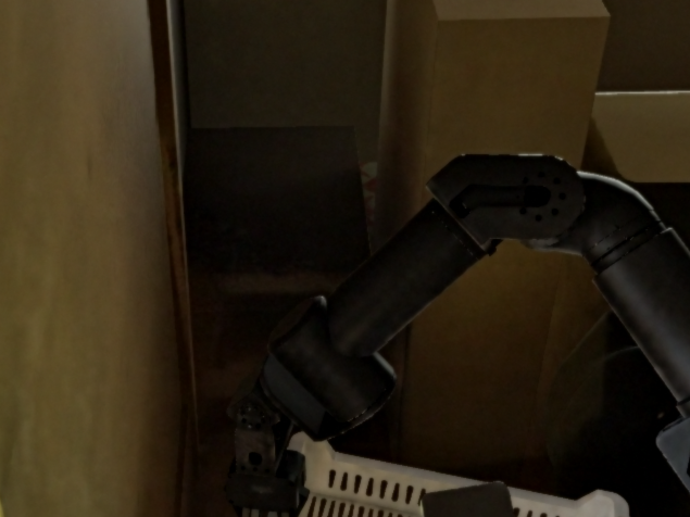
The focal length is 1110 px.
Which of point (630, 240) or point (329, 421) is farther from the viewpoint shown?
point (329, 421)

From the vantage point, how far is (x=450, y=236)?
1076 mm

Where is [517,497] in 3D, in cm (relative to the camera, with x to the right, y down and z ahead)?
(21.2, 29.5, 138.6)

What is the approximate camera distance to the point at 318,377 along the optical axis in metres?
1.097

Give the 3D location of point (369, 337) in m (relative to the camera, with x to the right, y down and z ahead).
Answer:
(0.024, 0.077, 1.094)

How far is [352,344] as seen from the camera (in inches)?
43.04

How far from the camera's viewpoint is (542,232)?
1025 millimetres

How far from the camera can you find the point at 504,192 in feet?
3.413

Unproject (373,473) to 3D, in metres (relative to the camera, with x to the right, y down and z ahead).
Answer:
(0.036, 0.270, 1.402)

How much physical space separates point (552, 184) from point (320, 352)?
268 mm

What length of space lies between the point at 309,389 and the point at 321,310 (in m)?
0.083

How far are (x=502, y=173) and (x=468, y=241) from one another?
0.078m

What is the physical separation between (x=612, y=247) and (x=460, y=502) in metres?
0.519

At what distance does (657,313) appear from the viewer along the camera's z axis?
3.370ft

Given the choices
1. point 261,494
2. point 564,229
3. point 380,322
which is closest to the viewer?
point 564,229

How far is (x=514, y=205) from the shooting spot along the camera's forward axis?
103.7 cm

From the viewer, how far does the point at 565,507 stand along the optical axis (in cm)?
138.2

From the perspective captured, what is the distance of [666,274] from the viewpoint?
3.372 feet

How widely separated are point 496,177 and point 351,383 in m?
0.243

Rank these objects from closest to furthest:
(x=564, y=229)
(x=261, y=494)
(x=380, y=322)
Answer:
1. (x=564, y=229)
2. (x=380, y=322)
3. (x=261, y=494)

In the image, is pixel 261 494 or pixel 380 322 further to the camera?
pixel 261 494

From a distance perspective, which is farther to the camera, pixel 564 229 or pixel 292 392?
pixel 292 392

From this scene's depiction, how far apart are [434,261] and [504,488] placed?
510 mm
